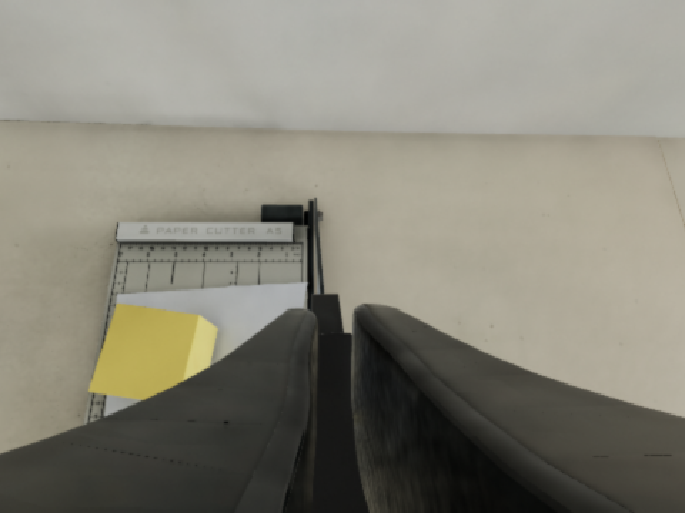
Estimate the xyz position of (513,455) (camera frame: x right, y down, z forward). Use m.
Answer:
(0.009, 0.010, 0.020)

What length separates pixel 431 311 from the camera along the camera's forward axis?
0.374 m

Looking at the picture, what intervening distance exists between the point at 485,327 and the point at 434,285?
0.200ft

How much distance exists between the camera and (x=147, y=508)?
0.050ft

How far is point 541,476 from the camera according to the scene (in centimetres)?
1.8

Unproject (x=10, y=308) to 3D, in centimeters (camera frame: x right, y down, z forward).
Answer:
(-31.9, 5.0, 33.9)

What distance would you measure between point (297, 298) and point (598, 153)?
1.259 ft

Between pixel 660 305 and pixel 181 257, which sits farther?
pixel 660 305

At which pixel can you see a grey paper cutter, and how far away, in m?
(139, 265), 0.330 m

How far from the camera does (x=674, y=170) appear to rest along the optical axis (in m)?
0.454

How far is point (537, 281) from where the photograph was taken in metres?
0.394

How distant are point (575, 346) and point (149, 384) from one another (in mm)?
373

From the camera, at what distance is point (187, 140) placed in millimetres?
415

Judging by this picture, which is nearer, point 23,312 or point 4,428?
point 4,428

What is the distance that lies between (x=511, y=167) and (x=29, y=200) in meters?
0.525

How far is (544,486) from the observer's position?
1.7cm

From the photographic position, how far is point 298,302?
0.329 metres

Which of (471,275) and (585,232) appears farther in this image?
(585,232)
